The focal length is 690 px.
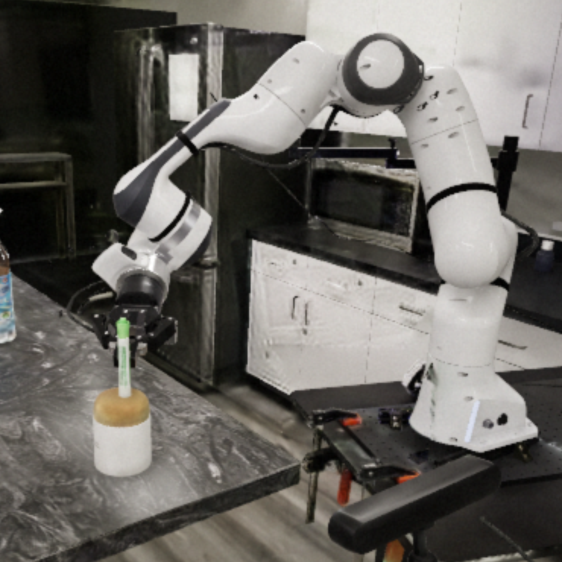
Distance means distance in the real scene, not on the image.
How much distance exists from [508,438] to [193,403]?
55.6 centimetres

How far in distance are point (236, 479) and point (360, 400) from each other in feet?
1.702

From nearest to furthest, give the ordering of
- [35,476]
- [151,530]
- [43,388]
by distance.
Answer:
[151,530] → [35,476] → [43,388]

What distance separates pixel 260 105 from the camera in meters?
1.115

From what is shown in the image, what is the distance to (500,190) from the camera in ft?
4.972

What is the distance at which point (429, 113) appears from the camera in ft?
3.690

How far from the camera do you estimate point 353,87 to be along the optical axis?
3.544 ft

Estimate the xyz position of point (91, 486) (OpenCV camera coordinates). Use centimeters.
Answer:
(-27.5, 29.9, 95.9)

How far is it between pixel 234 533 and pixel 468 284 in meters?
1.671

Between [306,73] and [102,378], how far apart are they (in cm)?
67.9

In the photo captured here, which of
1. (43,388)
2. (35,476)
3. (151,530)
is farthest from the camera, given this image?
(43,388)

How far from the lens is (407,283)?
2.667 metres

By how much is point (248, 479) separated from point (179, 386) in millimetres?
349

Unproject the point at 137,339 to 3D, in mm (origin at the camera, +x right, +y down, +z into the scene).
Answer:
(-215, 88, 1011)

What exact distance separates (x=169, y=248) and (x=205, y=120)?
0.705 feet

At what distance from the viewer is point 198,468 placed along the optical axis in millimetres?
1031

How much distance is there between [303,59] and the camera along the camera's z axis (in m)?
1.117

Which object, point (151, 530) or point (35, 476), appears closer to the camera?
point (151, 530)

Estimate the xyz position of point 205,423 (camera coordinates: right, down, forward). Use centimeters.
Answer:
(-13.1, 24.8, 117.7)

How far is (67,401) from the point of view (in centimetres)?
121.7

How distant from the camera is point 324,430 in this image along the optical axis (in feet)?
4.343

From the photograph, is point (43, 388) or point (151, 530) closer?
point (151, 530)
